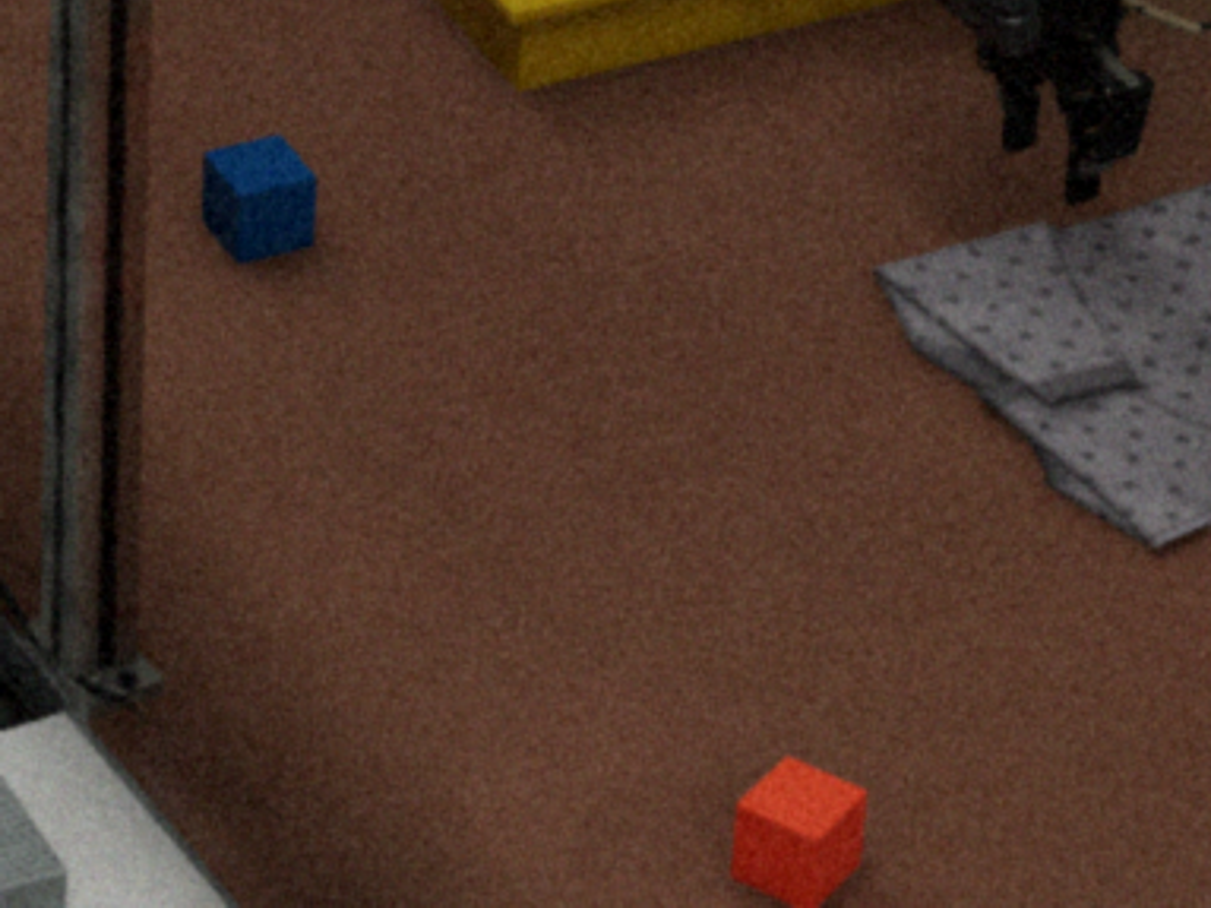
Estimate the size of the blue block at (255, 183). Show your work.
True span ≈ 6.9 cm
Opposite edges: (246, 143), (272, 256)
Span in the image = √((272 − 246)² + (256 − 143)²) = 116 px
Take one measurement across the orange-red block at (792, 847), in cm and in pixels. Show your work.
True span ≈ 7.1 cm
Opposite edges: (771, 895), (826, 772)
Span in the image = √((826 − 771)² + (895 − 772)²) = 135 px
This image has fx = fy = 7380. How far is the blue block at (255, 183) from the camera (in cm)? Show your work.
Depth = focal length × true span / span in the image = 7380 × 6.9 / 116 = 439.0 cm
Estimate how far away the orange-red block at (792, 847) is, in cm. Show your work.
Depth = focal length × true span / span in the image = 7380 × 7.1 / 135 = 388.1 cm
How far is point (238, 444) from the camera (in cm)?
420.1
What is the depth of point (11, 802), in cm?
386.3
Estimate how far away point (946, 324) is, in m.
4.353
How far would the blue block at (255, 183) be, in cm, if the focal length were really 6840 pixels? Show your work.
Depth = focal length × true span / span in the image = 6840 × 6.9 / 116 = 406.9 cm
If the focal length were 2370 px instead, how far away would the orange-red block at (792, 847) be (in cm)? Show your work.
Depth = focal length × true span / span in the image = 2370 × 7.1 / 135 = 124.6 cm
